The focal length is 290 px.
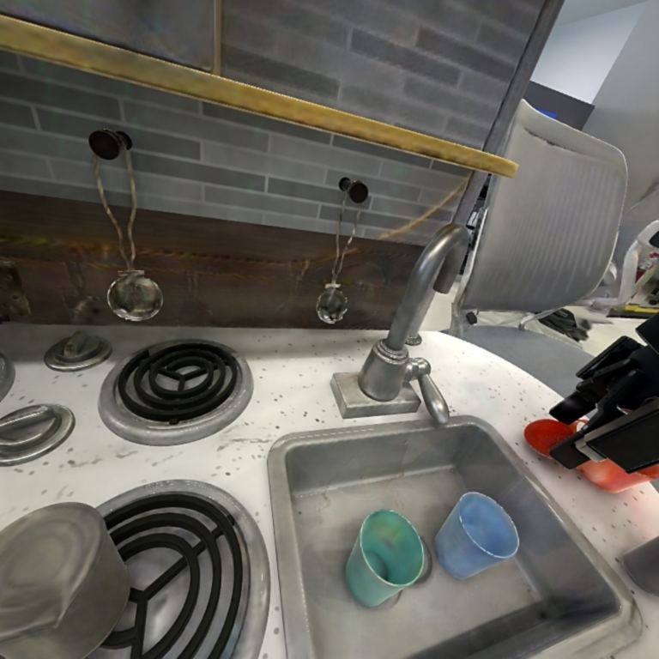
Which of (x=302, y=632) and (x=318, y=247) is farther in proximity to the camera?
(x=318, y=247)

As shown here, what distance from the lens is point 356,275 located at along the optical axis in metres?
0.40

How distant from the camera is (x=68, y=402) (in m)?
0.25

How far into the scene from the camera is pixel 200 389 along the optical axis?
0.890ft

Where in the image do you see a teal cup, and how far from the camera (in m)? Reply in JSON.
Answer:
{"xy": [385, 541], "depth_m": 0.248}

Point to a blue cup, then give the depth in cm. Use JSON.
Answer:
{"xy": [485, 537], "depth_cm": 26.7}

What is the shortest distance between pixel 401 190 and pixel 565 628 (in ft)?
1.26

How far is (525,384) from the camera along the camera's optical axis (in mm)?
417

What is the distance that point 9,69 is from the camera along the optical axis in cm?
19.6

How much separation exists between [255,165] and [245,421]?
23.6 centimetres

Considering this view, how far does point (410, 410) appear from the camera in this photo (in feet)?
1.06

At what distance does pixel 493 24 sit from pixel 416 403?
0.35 meters

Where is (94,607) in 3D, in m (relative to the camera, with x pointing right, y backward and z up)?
(-0.097, -0.120, -0.115)

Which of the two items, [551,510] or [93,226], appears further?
[93,226]

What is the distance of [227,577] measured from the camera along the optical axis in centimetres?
17.4

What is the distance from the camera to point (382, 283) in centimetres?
41.4

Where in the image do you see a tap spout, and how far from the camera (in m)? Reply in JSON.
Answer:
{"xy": [456, 246], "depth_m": 0.280}

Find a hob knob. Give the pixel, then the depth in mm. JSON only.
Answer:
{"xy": [37, 421], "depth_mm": 219}

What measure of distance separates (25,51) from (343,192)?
9.16 inches

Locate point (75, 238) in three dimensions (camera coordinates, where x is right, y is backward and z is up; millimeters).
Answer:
(-250, -286, 89)

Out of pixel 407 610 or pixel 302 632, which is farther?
pixel 407 610
